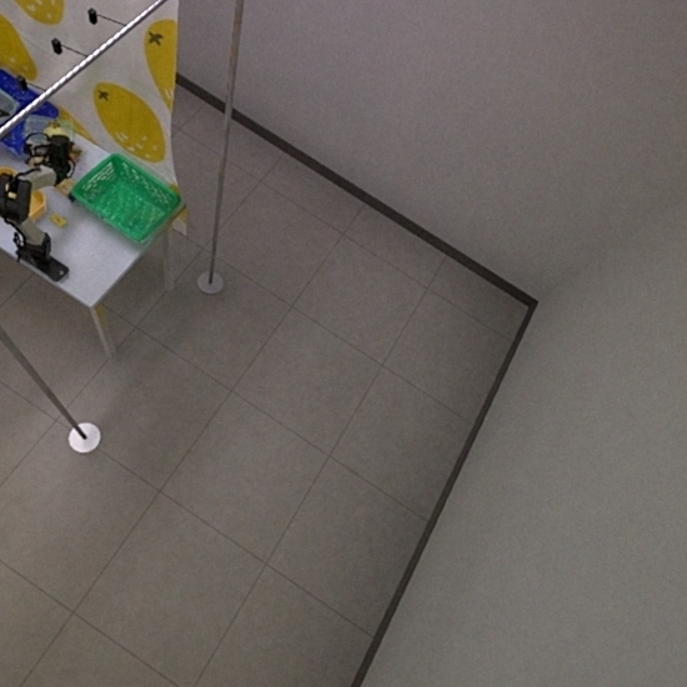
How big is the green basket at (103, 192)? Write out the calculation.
True span ≈ 35.7 cm
Edge pixels: (90, 169), (162, 222)
Span in pixels = √((162 − 90)² + (222 − 169)²) = 89 px
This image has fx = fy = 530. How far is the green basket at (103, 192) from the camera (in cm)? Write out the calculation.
Depth = focal length × true span / span in pixels = 530 × 35.7 / 89 = 212.6 cm
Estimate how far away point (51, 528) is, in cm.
237.6
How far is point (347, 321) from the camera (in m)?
3.017
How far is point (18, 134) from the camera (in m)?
2.204
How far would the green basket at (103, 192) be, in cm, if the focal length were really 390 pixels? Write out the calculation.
Depth = focal length × true span / span in pixels = 390 × 35.7 / 89 = 156.4 cm
